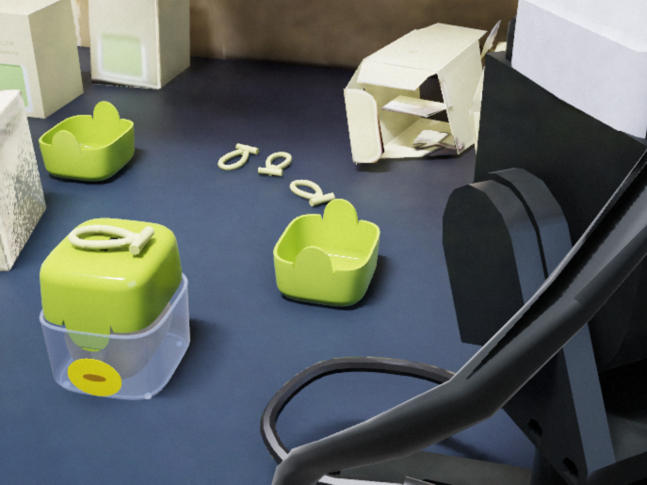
Hey, how wide's the green open container at (330, 250)? (in cm) Return JSON. Answer: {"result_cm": 4.5}
Calculate the distance from the empty cream box at (396, 93) to the green open container at (330, 250). (in cm) Return JSON. Answer: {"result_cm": 16.4}
